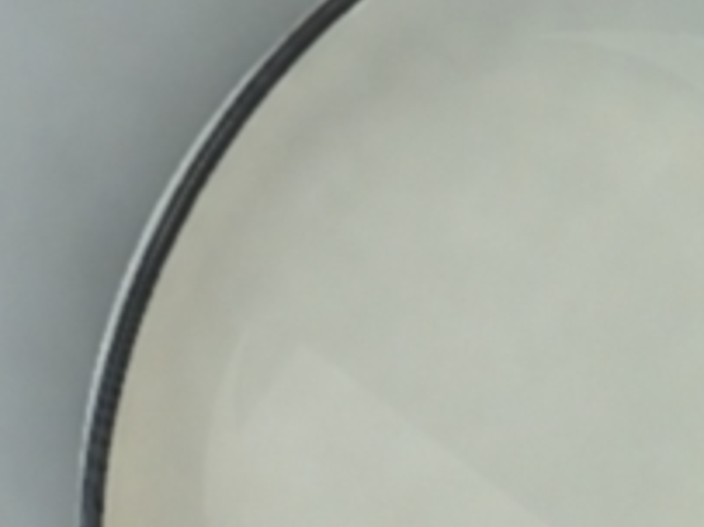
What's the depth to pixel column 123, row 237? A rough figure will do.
17 centimetres
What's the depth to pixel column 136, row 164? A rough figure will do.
17 centimetres
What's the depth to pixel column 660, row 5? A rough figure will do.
19 centimetres
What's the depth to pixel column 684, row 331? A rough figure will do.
21 centimetres
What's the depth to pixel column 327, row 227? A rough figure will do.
17 centimetres
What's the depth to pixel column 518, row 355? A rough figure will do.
19 centimetres
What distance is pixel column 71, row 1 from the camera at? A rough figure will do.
16 centimetres
